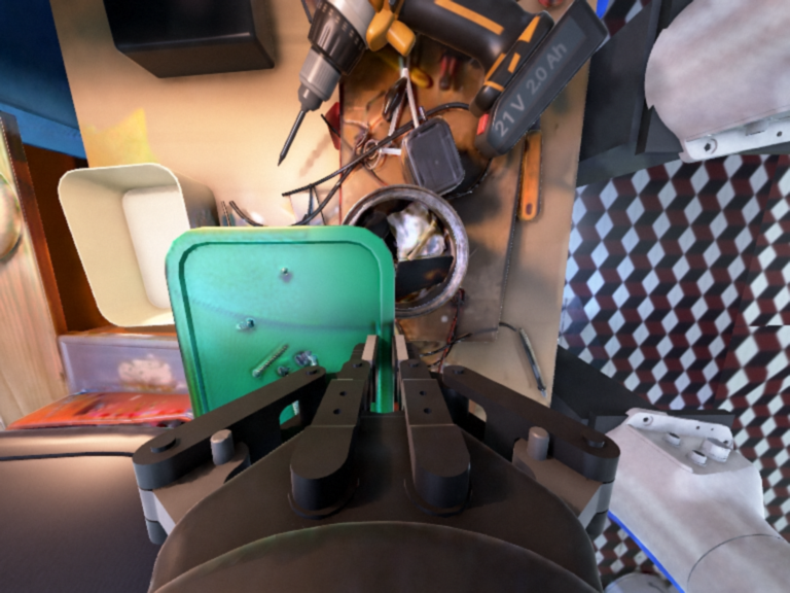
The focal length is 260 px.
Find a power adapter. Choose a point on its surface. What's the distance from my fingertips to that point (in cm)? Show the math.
Where the fingertips would meet: at (385, 356), depth ≈ 15.3 cm
Power adapter: at (427, 149), depth ≈ 23.0 cm
Ahead = object depth − fingertip depth = 23.0 − 15.3 = 7.7 cm
Right of the fingertips ≈ 3.4 cm
Down from the fingertips ≈ -16.4 cm
Distance = √(ahead² + right² + down²) = √(7.7² + 3.4² + (-16.4)²) = 18.4 cm
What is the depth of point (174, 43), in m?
0.246
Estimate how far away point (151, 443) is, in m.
0.067
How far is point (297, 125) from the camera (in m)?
0.262
